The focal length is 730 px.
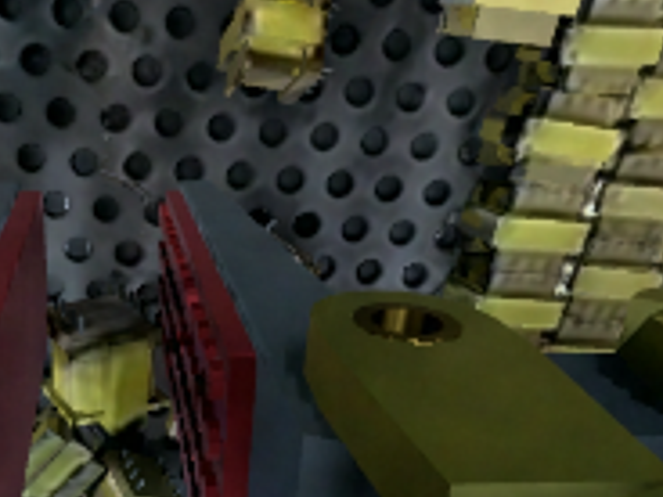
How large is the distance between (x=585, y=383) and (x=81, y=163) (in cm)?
11.0

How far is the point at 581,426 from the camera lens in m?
0.034

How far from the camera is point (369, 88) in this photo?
0.149 meters

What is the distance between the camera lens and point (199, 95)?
0.453 ft

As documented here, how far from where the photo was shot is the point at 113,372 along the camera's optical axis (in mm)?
91

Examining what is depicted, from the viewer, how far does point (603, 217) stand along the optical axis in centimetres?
15.7

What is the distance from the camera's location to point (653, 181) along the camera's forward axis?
15.7cm

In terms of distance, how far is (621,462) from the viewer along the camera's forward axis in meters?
0.031

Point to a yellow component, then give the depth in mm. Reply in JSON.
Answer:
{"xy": [596, 289], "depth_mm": 160}

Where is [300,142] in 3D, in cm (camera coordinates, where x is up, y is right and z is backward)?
(2.0, -0.7, -14.7)

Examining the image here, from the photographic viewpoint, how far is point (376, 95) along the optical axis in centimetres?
14.9

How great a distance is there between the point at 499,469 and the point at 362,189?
125 mm

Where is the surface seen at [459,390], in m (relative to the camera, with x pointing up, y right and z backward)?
(-0.007, 0.006, -0.036)
